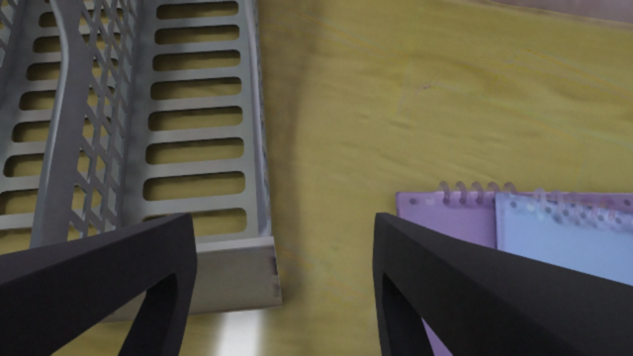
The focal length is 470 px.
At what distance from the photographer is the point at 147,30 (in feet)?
1.06

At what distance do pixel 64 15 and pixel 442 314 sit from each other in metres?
0.21

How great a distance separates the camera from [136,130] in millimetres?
286

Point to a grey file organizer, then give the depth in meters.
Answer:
[253, 286], 0.208 meters

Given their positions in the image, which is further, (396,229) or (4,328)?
(396,229)

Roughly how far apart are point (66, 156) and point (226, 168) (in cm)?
9.3

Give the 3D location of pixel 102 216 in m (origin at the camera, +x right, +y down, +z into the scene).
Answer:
(-0.104, 0.019, 0.231)

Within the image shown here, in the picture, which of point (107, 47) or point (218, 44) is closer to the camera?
point (107, 47)

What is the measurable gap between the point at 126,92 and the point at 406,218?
19.0 cm

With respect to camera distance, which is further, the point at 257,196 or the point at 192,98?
the point at 192,98

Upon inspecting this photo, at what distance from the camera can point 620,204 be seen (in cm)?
27.2

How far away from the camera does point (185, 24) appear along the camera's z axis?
32.8 centimetres

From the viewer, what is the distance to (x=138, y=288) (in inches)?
2.89

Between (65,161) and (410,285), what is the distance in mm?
175

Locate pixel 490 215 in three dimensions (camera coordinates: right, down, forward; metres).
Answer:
(0.098, 0.021, 0.267)

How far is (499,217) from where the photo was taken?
25.8 cm

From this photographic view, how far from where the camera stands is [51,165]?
0.597 feet

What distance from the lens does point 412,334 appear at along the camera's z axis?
8.5cm
